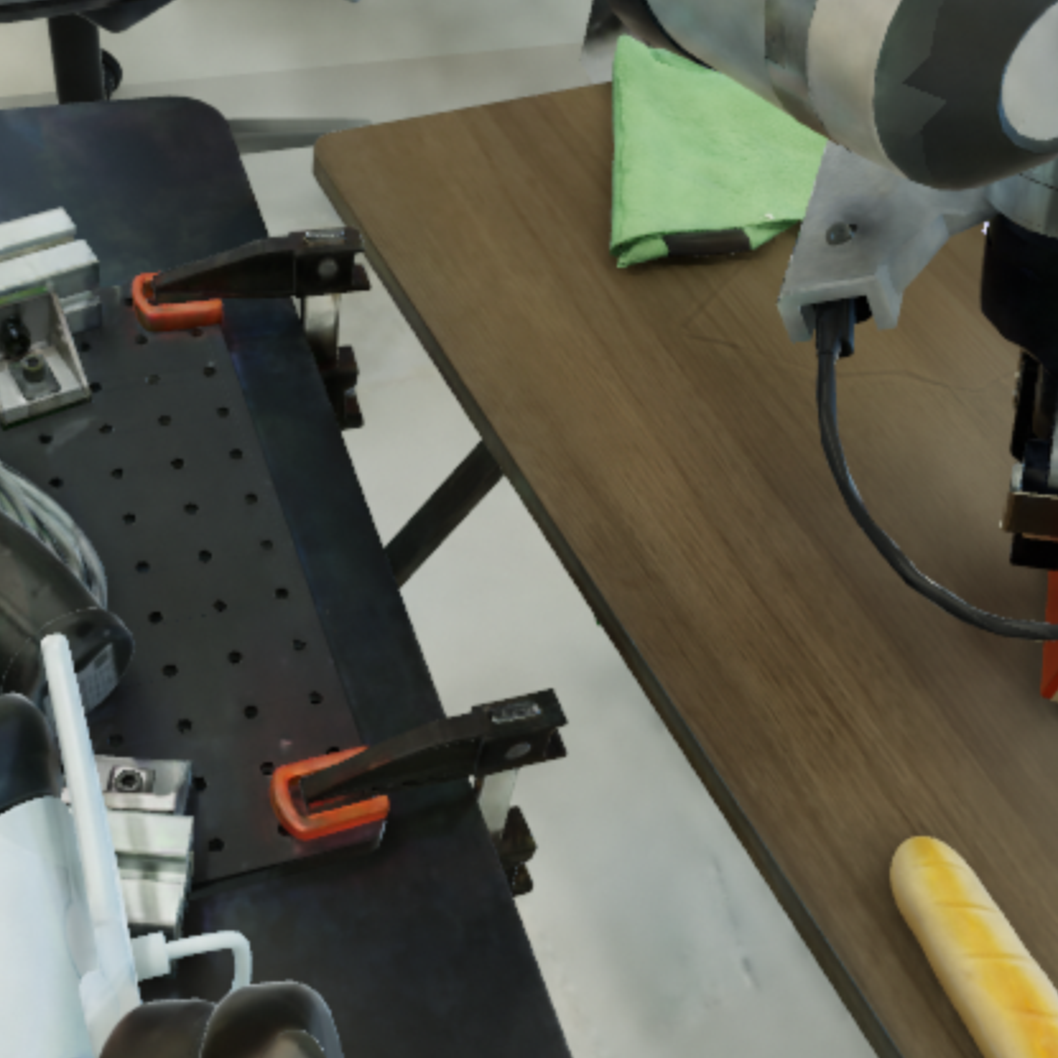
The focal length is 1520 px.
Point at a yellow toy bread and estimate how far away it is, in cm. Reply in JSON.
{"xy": [1003, 982], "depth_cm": 54.1}
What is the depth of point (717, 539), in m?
0.686
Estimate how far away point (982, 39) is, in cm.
38.4
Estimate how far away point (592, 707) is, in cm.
147.6
